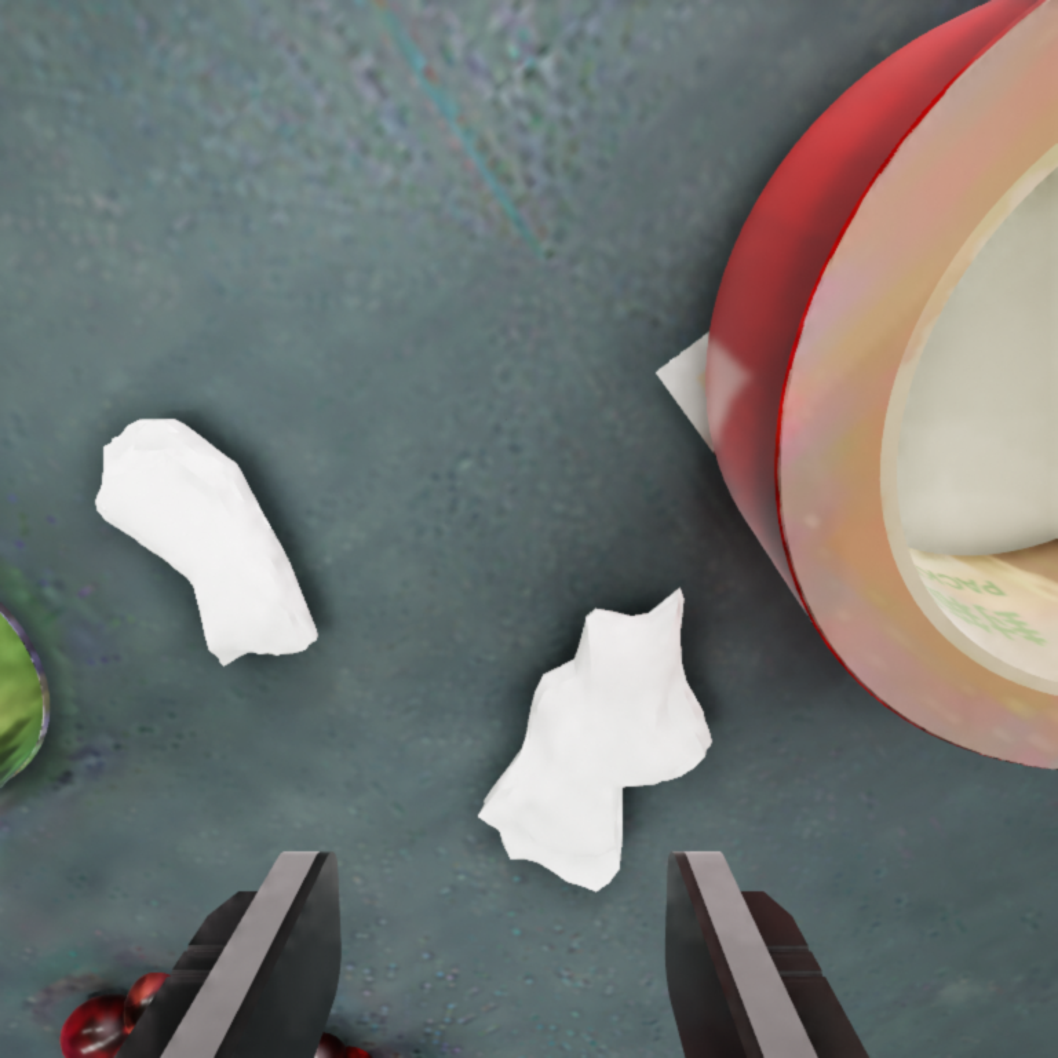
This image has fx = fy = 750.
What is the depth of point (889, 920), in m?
0.186
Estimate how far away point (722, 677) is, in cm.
15.9
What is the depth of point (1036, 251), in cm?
12.3
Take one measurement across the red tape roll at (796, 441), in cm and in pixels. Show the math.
True size ≈ 8.6 cm
Edge pixels: (881, 62), (881, 703)
Apparent size = 703 − 62 = 641 px
